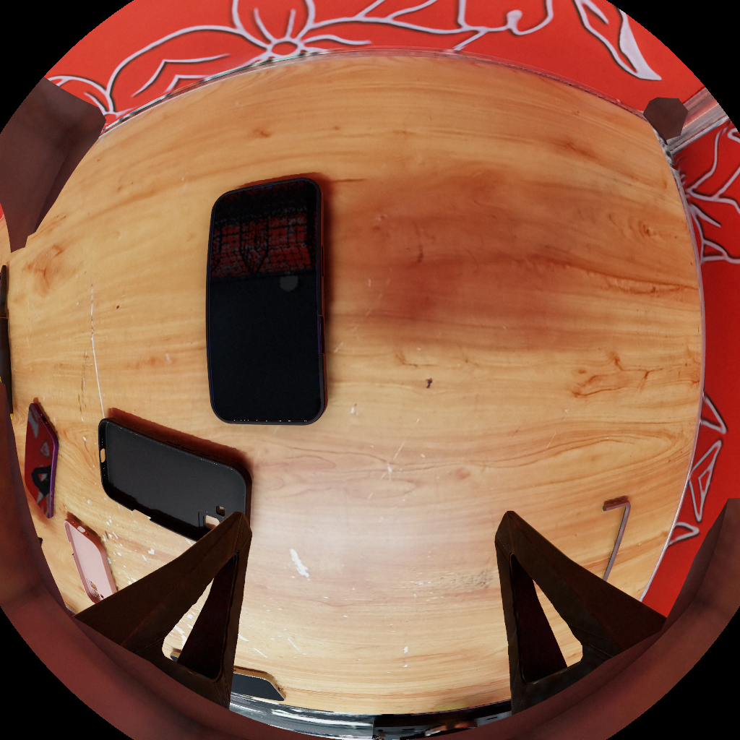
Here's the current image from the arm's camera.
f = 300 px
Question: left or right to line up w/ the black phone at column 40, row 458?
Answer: Left.

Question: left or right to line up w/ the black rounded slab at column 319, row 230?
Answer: Left.

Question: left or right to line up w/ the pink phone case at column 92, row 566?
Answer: Left.

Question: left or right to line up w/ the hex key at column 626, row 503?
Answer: Right.

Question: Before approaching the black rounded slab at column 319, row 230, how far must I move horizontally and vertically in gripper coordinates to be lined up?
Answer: Left: 3.1 cm and up: 9.7 cm.

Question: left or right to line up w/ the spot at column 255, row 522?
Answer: Left.

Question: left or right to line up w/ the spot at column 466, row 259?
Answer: Right.

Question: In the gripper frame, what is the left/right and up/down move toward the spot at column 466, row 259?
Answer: Right: 5.6 cm and up: 8.2 cm.

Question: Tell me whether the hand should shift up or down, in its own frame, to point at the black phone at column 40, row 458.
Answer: Down.

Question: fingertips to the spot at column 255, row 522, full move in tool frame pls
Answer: Left: 8.3 cm, down: 8.6 cm and forward: 6.2 cm.

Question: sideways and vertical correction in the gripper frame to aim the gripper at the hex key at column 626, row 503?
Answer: Right: 21.1 cm and down: 8.0 cm.

